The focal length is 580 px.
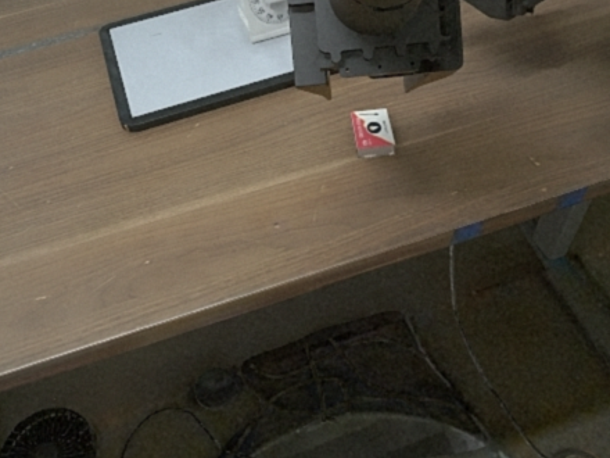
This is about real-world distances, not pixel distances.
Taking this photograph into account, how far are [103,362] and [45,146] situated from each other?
0.93 m

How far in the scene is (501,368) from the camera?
1329 millimetres

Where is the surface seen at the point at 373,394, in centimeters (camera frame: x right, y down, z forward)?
(15.0, 36.5, 127.9)

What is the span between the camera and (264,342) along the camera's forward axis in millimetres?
1411

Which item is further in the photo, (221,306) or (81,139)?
(81,139)

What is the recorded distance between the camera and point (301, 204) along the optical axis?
524 millimetres

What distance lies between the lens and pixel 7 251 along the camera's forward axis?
0.51m

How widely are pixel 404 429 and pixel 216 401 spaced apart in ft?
1.36

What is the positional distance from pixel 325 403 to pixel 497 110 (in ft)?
2.83

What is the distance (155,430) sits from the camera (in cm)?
128.9

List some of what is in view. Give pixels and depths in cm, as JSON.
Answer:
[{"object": "whiteboard", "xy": [187, 61], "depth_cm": 66.2}]

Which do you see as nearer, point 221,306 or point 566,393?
point 221,306

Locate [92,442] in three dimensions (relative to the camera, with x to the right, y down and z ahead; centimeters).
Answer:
(-44.9, 44.8, 120.2)

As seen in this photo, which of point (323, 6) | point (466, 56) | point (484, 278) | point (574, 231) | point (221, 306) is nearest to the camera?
point (323, 6)

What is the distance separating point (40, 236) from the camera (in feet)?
1.71

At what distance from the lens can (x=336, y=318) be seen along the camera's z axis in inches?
56.65

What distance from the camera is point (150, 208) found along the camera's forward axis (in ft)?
1.75

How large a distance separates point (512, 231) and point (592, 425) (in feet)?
1.74
